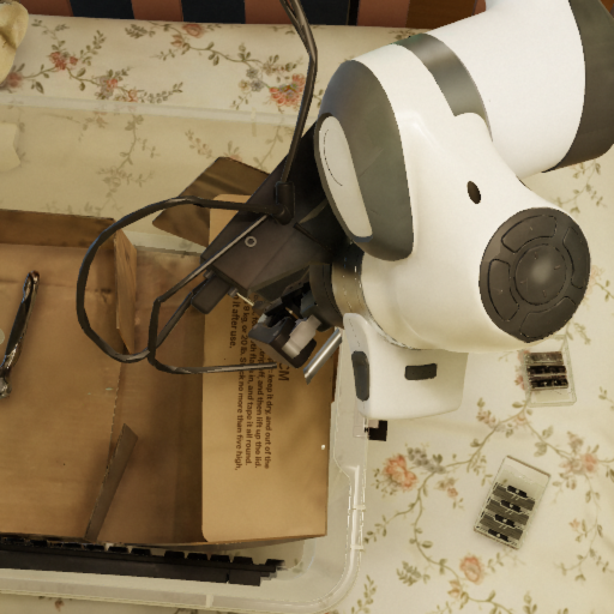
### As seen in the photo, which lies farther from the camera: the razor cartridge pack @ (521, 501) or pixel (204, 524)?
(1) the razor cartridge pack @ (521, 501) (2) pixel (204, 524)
(1) the razor cartridge pack @ (521, 501)

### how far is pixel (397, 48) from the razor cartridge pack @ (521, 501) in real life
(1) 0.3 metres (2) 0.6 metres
(2) 0.6 metres

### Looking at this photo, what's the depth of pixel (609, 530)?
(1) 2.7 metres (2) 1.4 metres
(2) 1.4 metres

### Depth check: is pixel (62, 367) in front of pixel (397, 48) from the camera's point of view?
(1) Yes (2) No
(2) No

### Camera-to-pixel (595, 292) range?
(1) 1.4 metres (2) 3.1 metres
(1) 1.4 metres

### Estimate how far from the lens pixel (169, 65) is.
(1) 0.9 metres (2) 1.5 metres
(2) 1.5 metres

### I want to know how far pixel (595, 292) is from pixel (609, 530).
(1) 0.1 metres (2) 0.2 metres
(2) 0.2 metres

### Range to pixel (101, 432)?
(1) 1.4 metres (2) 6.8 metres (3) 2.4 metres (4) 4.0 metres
(1) 1.4 metres

